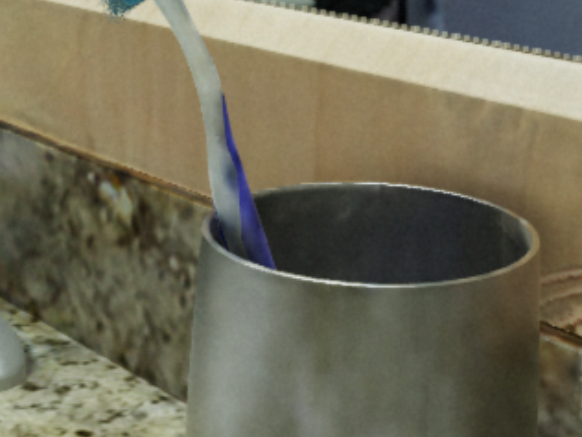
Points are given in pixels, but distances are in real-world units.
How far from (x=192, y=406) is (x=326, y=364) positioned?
4.6 centimetres

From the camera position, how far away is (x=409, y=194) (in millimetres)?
313

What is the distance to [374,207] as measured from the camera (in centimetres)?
31.7

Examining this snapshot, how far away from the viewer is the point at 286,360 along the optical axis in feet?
0.821

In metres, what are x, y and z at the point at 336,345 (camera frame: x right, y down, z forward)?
(0.009, 0.026, 0.246)

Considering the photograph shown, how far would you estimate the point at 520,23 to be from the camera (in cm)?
31.1

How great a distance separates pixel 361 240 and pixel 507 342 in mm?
72

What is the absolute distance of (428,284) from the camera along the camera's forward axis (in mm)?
243

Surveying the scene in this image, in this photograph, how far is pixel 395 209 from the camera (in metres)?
0.316

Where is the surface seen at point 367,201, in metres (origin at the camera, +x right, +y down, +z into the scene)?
(0.020, -0.004, 0.316)

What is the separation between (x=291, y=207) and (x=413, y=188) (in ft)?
0.105

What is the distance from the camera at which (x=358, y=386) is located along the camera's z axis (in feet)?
0.809

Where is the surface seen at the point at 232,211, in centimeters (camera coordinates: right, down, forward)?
(-1.3, -0.2, 28.0)

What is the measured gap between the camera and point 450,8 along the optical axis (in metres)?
0.328

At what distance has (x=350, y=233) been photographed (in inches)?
12.57
